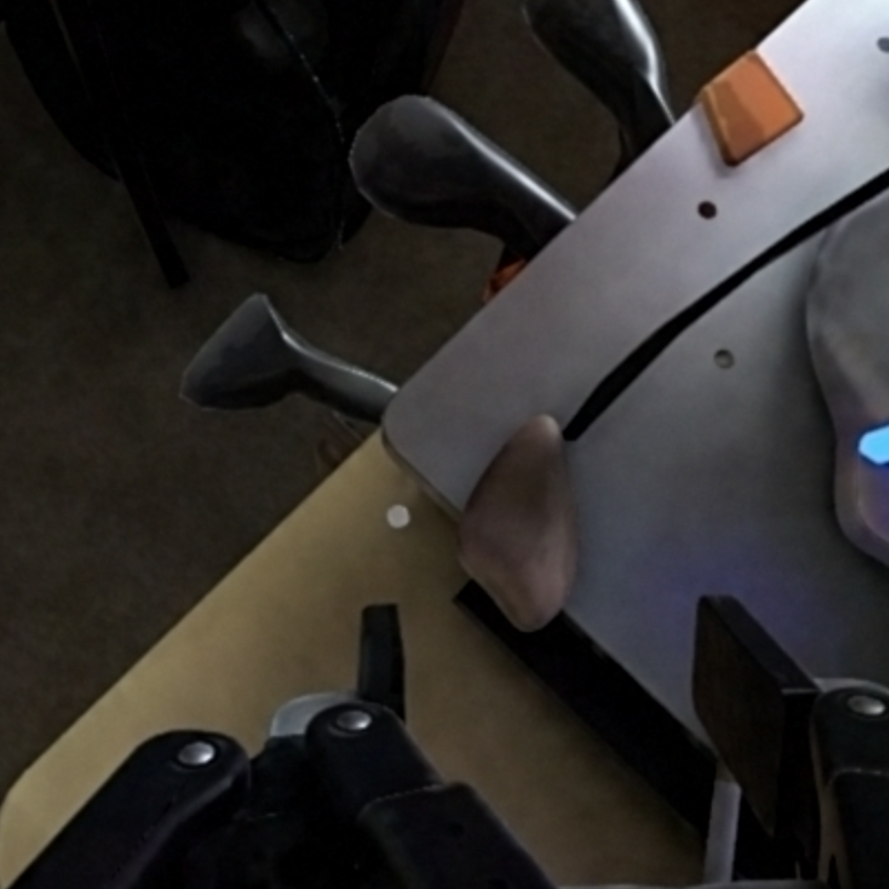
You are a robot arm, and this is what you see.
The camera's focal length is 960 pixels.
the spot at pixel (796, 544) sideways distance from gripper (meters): right: 0.099
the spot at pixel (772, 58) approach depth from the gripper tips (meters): 0.208
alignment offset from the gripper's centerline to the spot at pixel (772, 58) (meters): right: 0.111; up: 0.127
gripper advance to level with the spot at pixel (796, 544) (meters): 0.122
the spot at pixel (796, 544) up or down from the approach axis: down
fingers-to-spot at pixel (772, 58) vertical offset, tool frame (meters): up: 0.127
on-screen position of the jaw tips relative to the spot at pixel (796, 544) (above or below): below
